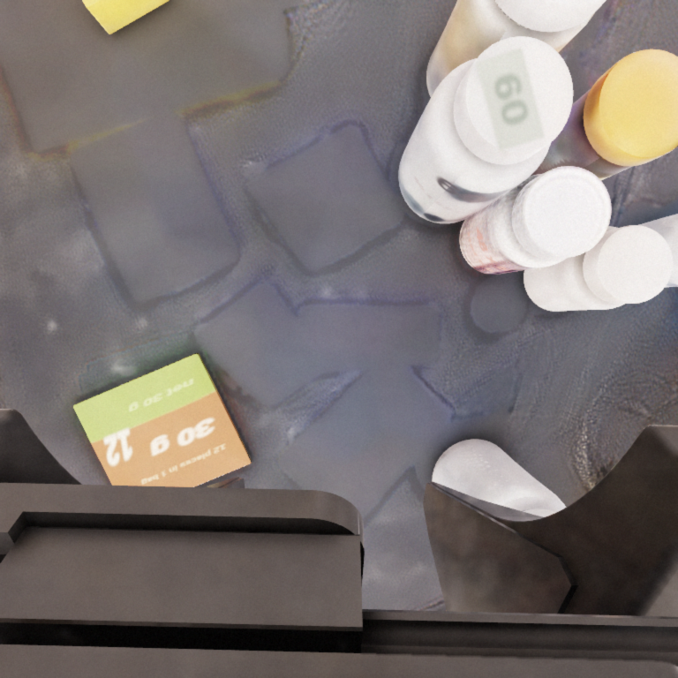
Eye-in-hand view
* **point (602, 202) behind point (192, 611) (depth):** 14.9 cm.
* **point (485, 245) distance to camera:** 22.0 cm.
* **depth order the green brown medicine carton near (159, 420) vs point (502, 68) - farther:** The green brown medicine carton near (159, 420).
* **front-most of point (175, 403), point (455, 536):** Point (455, 536).
* **measured distance point (597, 195) to point (602, 202):** 0.4 cm.
* **point (597, 195) camera depth:** 18.1 cm.
* **the green brown medicine carton near (159, 420) to point (485, 245) dist:** 20.4 cm.
